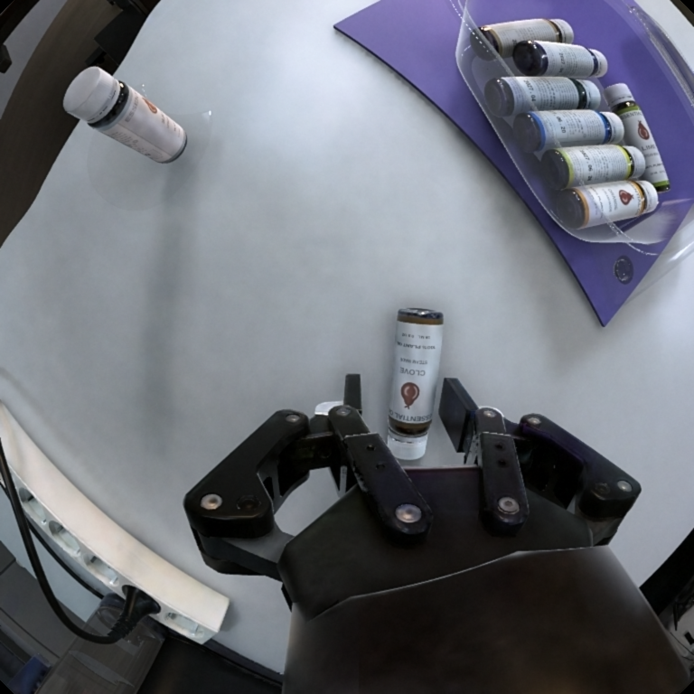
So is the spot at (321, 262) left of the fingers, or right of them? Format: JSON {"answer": "left"}
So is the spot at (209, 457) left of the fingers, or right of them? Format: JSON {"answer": "left"}
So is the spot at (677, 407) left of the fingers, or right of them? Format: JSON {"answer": "right"}
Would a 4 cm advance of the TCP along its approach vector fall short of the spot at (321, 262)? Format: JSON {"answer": false}
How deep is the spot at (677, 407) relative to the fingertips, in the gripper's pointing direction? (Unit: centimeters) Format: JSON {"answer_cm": 0.6}
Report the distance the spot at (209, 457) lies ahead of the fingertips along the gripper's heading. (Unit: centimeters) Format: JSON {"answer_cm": 0.7}
